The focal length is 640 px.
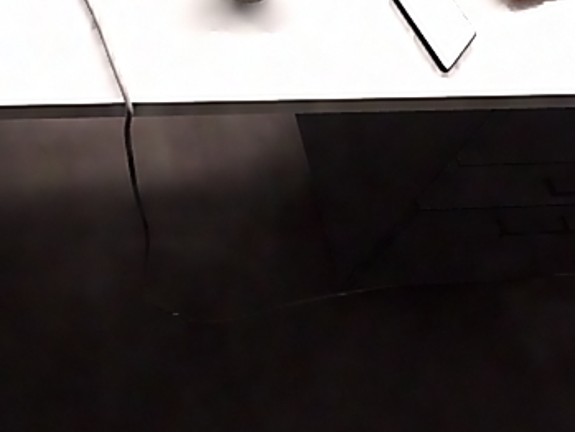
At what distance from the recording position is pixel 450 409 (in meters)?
1.368

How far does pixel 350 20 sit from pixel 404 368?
0.841 meters

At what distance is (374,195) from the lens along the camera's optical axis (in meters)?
1.229

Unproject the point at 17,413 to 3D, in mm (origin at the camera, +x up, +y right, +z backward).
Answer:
(-346, -486, -1132)

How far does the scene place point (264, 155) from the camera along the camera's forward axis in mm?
1520

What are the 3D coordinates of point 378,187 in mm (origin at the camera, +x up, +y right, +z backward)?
(61, 146, -1213)

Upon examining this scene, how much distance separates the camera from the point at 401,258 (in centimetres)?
126.9

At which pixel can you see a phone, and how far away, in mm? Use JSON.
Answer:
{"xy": [434, 32], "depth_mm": 719}

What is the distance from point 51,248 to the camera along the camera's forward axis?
4.193ft

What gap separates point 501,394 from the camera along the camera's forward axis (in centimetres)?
141.1

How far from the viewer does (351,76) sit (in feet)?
2.209

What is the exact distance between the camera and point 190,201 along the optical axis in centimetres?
141.3
